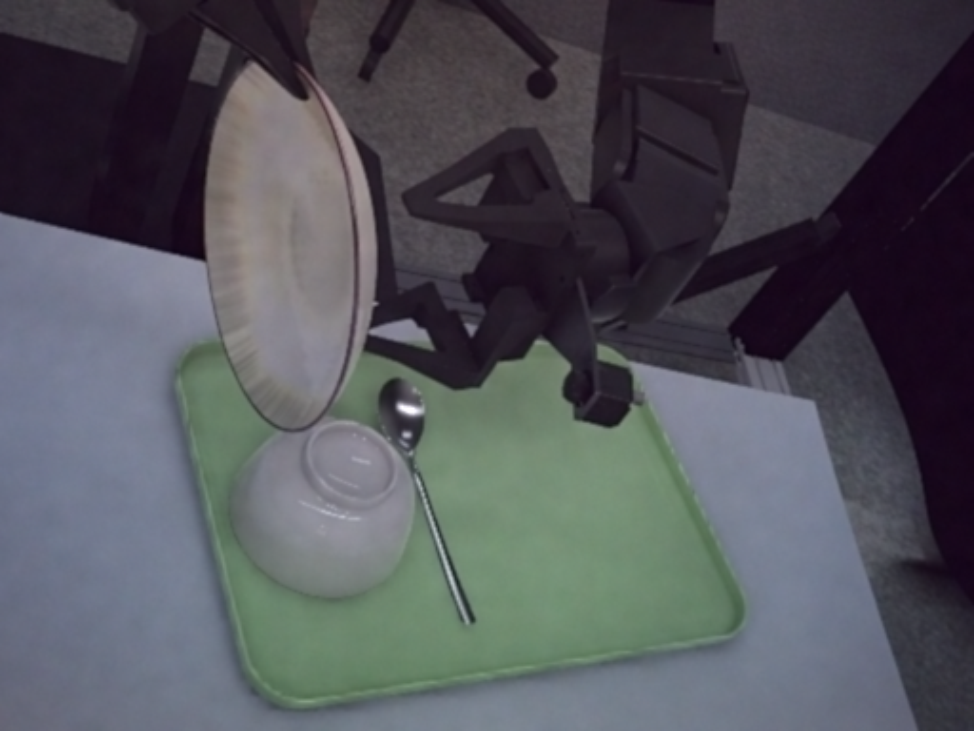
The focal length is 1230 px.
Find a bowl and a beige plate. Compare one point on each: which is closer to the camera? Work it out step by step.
Bowl: pixel (335, 482), depth: about 73.1 cm
Beige plate: pixel (303, 263), depth: about 63.2 cm
Compare the depths: 63.2 < 73.1
Closer: beige plate
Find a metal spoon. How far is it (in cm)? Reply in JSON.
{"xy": [398, 412], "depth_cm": 86.3}
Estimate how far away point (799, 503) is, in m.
0.995
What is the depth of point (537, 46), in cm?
236.9
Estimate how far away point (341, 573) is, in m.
0.736
